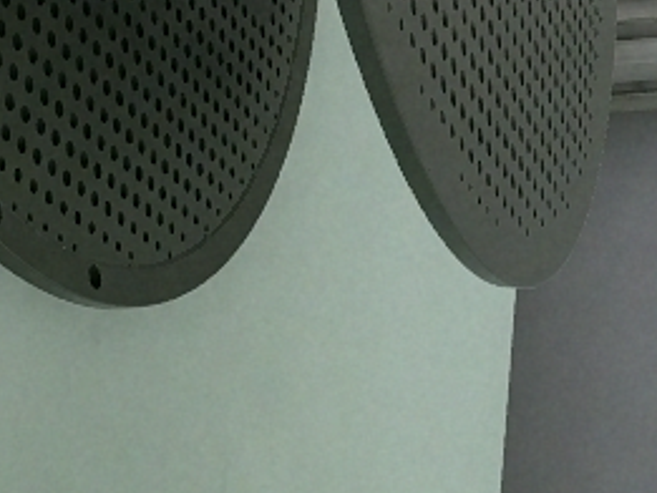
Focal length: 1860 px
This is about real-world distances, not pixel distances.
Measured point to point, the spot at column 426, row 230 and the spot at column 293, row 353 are 10.2 centimetres apart.
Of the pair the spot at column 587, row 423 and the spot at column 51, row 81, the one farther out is the spot at column 587, row 423.
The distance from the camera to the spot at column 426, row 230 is 46.5 centimetres.
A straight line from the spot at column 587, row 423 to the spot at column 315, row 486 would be 24.9 centimetres long.
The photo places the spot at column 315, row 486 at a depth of 38.0 centimetres.
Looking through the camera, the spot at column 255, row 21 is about 35.5 centimetres away.
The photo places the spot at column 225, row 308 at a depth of 34.0 centimetres.
